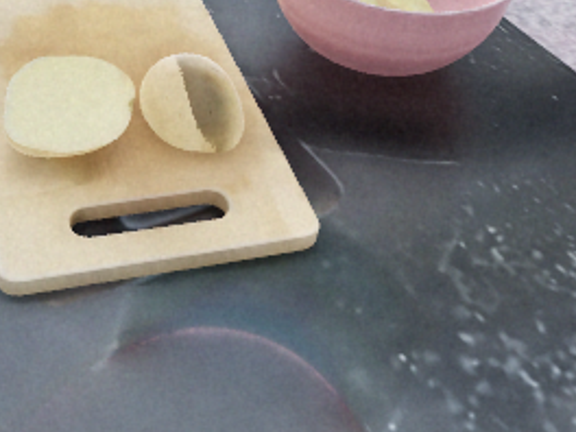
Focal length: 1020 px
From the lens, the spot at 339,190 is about 54.8 cm away.
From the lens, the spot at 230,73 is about 59.0 cm away.
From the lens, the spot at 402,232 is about 53.3 cm away.
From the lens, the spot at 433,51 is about 57.3 cm away.
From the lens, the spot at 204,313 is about 47.5 cm away.
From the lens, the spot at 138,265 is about 47.7 cm away.
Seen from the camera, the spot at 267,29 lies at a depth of 64.5 cm.
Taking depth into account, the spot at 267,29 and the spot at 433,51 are 12.0 cm apart.
